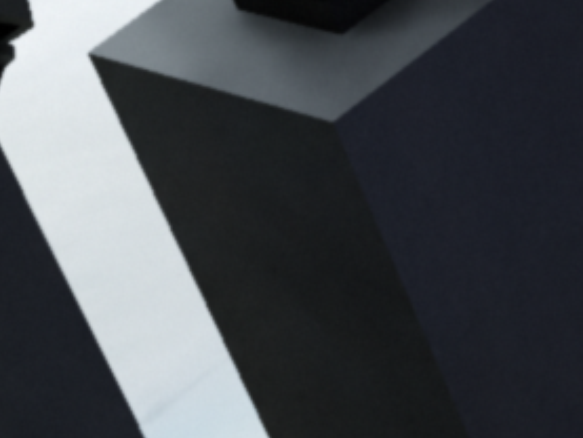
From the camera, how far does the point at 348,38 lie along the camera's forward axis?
1.03 metres

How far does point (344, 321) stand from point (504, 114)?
9.2 cm

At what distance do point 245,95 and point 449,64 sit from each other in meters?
0.07

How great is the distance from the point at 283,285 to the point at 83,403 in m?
0.59

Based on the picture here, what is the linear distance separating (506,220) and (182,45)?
0.414 ft

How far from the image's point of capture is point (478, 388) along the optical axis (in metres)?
1.04

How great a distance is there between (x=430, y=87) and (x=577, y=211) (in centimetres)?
7.9

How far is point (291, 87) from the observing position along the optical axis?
3.338ft

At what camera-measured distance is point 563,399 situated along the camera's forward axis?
1.07 m

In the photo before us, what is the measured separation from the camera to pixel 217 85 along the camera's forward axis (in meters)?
1.04

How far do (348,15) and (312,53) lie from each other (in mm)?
17

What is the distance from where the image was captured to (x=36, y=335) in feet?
5.38

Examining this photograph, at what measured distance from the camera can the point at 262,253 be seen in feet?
3.56

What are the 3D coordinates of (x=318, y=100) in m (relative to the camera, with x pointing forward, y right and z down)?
(1.003, 0.008, -0.037)

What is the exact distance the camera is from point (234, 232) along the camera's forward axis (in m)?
1.09

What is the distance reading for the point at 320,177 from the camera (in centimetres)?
101.7

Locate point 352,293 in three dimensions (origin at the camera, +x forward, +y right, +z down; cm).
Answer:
(104.9, 2.0, 2.4)

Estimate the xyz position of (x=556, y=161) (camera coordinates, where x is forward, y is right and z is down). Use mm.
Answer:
(1045, 86, -19)
